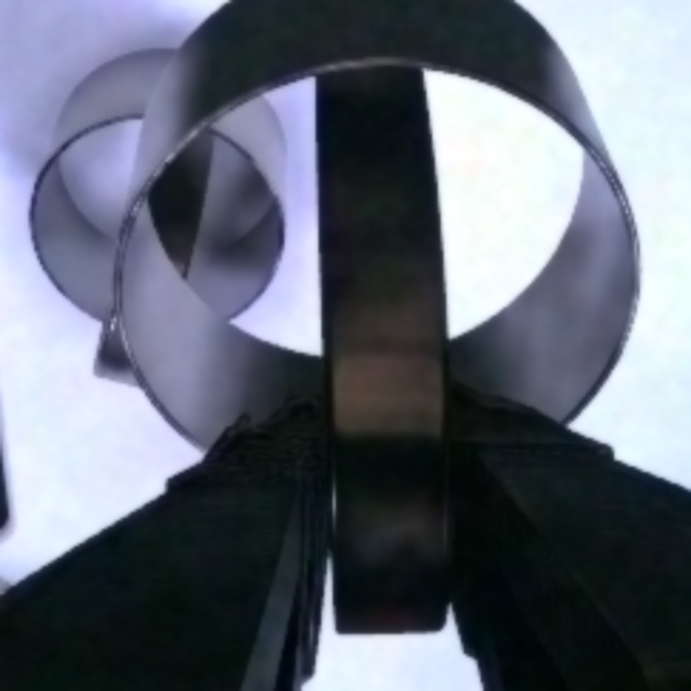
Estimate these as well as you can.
[INFO] pixel <55, 641> or the biscuit cutter at <373, 81> farther away: the biscuit cutter at <373, 81>
[INFO] nearest pick (pixel <52, 345>, pixel <328, 672>): pixel <52, 345>
[INFO] pixel <368, 52> distance to camera: 14.4 centimetres
